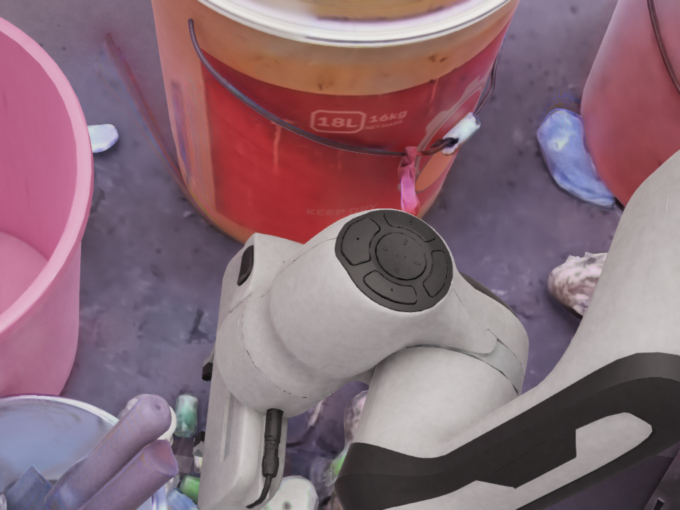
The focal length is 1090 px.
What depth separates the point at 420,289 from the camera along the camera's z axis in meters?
0.63

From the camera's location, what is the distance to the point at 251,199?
0.90 metres

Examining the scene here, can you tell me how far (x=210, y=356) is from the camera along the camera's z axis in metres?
0.86

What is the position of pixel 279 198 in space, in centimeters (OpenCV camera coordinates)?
(-4.8, -4.6, 87.7)

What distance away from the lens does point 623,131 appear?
3.104 feet

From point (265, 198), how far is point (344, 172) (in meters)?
0.08

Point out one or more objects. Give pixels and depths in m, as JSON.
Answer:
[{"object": "purple cylinder", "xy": [151, 477], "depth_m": 0.698}, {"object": "purple rod", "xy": [143, 422], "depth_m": 0.693}]

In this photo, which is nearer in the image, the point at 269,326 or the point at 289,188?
the point at 269,326

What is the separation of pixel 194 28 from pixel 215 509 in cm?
32.8

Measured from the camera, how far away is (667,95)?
0.87m

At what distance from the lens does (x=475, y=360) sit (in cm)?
66.9

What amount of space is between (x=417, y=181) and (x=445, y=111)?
100mm

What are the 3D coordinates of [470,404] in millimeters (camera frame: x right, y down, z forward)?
(78, 89, 651)

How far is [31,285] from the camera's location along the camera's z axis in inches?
25.99

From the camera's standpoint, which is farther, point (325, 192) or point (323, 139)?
point (325, 192)

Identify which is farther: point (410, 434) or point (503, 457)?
point (410, 434)

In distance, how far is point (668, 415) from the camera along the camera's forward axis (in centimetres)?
52.7

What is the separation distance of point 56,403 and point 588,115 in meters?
0.55
